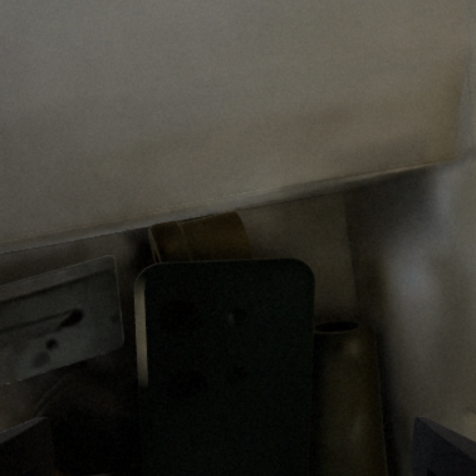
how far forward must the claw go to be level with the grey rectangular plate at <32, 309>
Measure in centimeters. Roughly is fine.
14 cm
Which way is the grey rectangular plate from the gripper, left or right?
left
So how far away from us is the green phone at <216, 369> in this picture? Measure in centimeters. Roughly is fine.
28 cm
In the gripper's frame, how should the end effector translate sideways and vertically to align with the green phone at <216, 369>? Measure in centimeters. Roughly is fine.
left 1 cm, down 4 cm
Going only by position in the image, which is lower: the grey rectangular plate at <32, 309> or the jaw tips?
the jaw tips
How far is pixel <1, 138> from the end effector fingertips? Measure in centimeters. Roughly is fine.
10 cm
